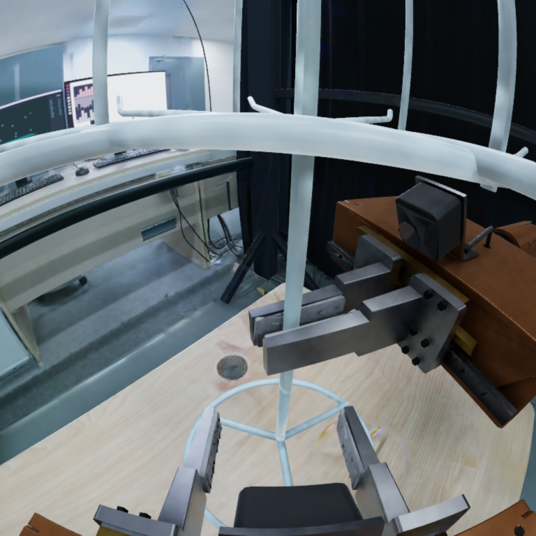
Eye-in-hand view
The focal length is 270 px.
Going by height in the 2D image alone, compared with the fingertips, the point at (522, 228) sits higher.
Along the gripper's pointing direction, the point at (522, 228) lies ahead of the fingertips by 56 millimeters.
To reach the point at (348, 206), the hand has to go right.
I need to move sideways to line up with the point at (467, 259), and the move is 87 millimeters right.
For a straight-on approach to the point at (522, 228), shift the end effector 194 millimeters right and 95 millimeters up.
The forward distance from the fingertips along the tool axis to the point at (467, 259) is 6 millimeters.
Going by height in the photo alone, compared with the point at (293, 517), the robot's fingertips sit higher.
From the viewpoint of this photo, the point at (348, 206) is 163 millimeters away.
